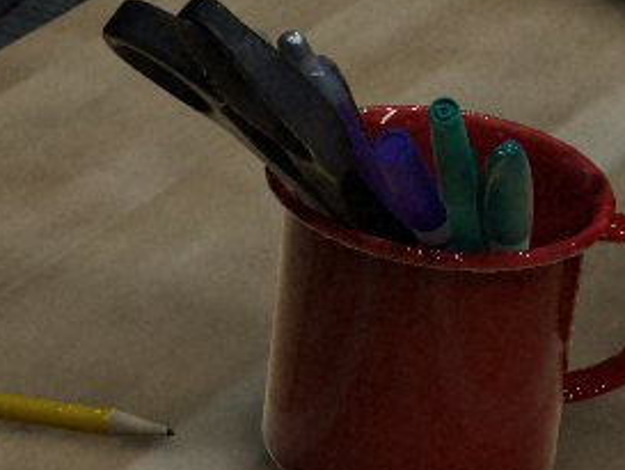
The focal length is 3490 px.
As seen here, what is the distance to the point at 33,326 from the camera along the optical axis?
992mm

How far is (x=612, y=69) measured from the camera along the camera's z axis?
1196mm

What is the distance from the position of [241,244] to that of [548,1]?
238mm

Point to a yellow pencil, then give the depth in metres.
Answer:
(117, 423), 0.936 metres

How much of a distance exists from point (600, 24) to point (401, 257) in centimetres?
37.8

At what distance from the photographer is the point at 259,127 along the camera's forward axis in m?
0.85

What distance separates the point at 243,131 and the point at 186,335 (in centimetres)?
14.6

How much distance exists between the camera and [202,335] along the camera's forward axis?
99.6 centimetres

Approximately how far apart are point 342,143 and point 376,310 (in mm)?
64

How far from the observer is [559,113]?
3.804 ft

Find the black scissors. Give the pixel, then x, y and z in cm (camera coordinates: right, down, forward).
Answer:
[218, 60], at (-2.2, -4.2, 83.5)

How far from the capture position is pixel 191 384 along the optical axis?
0.97 meters

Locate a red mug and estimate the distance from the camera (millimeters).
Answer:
(388, 365), 892 millimeters

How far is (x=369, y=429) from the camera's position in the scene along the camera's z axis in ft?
2.96

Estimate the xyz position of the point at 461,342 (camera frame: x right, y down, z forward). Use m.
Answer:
(0.038, 0.027, 0.888)

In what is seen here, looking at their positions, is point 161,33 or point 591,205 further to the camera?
point 591,205

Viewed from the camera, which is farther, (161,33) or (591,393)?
(591,393)

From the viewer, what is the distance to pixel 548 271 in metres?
0.89

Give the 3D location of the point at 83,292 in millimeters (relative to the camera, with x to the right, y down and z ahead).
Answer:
(-67, 17, 1014)
